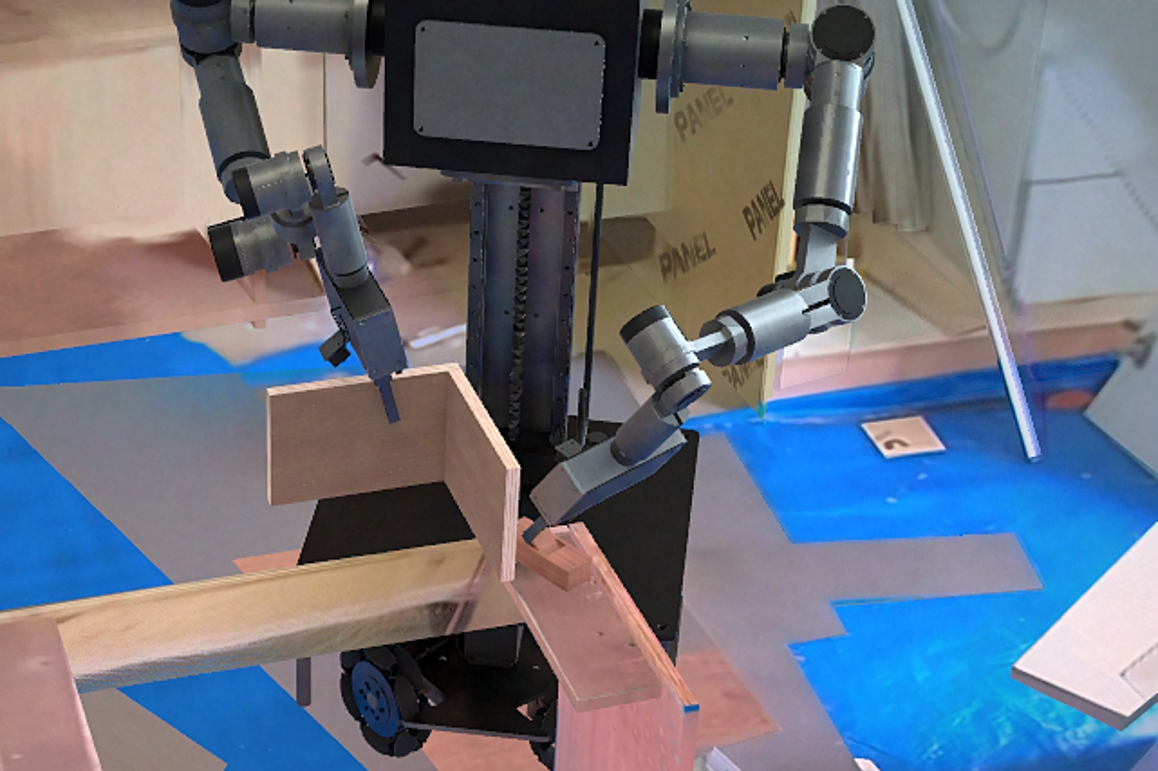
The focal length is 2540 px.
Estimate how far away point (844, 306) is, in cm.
273.4
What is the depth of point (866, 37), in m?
2.85
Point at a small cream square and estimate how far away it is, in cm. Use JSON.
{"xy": [896, 437], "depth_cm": 422.9}
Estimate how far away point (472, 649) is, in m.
3.44
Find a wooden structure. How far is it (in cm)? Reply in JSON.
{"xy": [42, 741], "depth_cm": 257.4}
